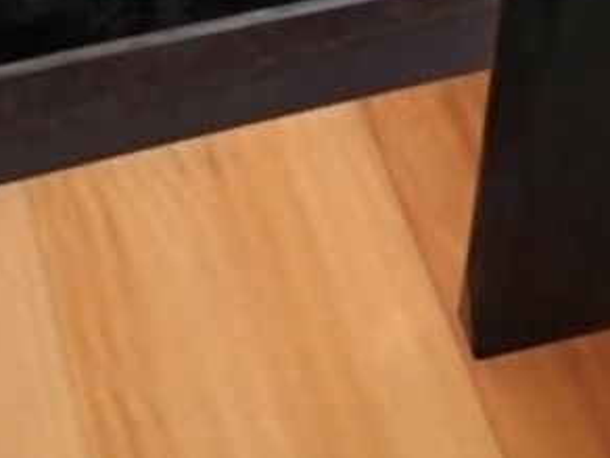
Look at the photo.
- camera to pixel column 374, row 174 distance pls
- 233 mm.
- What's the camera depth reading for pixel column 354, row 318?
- 217 mm.
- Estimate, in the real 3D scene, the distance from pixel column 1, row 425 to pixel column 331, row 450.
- 51 mm.
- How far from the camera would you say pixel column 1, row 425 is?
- 210 mm.
